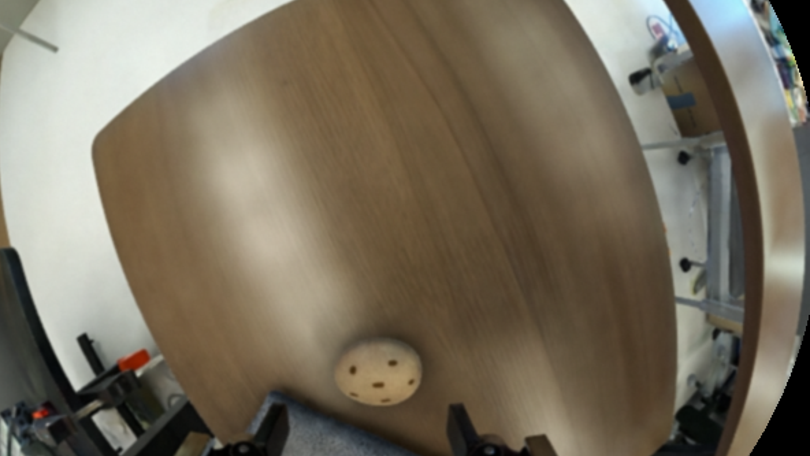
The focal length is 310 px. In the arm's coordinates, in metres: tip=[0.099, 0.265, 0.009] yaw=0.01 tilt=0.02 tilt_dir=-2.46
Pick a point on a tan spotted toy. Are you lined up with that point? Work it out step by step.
Tan spotted toy: at (367, 375)
Spot straight below the gripper: (368, 393)
Gap right in the picture ≈ -0.001 m
Gap up in the picture ≈ 0.013 m
Picture right, in the arm's axes = (cos(yaw), sin(yaw)) = (cos(0.01), sin(0.01)) = (1.000, 0.010)
Picture up, in the arm's axes = (-sin(yaw), cos(yaw)) = (-0.010, 1.000)
Move = gap right × picture right + gap up × picture up = -0.001 × (1.000, 0.010) + 0.013 × (-0.010, 1.000) = (-0.001, 0.013) m
Target = tip + move = (0.099, 0.265) + (-0.001, 0.013) = (0.098, 0.278) m
Distance to move = √((-0.001)² + 0.013²) = 0.013 m
Lined up (within 0.02 m)? 0.013 < 0.02, so yes
